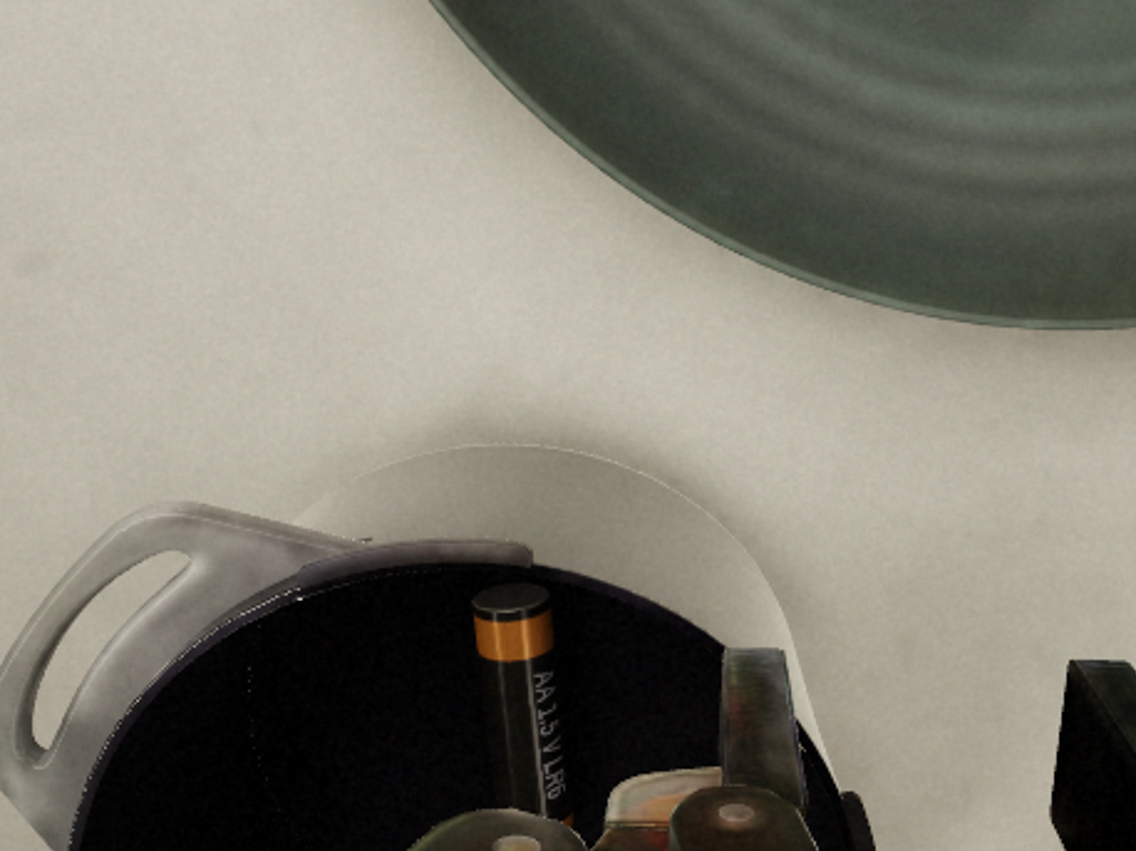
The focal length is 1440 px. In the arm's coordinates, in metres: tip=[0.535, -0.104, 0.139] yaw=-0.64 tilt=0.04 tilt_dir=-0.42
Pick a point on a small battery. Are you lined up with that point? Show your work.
Small battery: at (519, 661)
Where the gripper would land: (806, 480)
Error right in the image ≈ -0.052 m
Error up in the image ≈ -0.030 m
Image right, in the arm's axes = (cos(yaw), sin(yaw)) = (cos(-0.64), sin(-0.64)) = (0.802, -0.597)
Image up, in the arm's axes = (-sin(yaw), cos(yaw)) = (0.597, 0.802)
Move = error right × image right + error up × image up = -0.052 × (0.802, -0.597) + (-0.030) × (0.597, 0.802) = (-0.060, 0.007) m
New position = tip + move = (0.535, -0.104) + (-0.060, 0.007) = (0.475, -0.097) m
Distance to move = √((-0.060)² + 0.007²) = 0.060 m
Lined up (within 0.02 m)? 0.060 ≥ 0.02, so no
